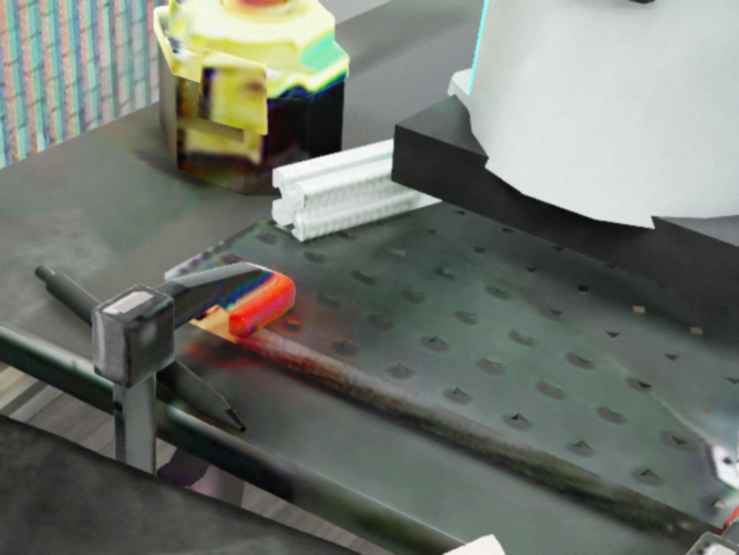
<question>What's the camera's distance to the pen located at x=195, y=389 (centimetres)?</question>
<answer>Approx. 51.8cm.</answer>
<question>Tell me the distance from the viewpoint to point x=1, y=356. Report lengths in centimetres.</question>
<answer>Approx. 57.8cm.</answer>
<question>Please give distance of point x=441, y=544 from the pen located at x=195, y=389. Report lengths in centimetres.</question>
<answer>Approx. 11.0cm.</answer>
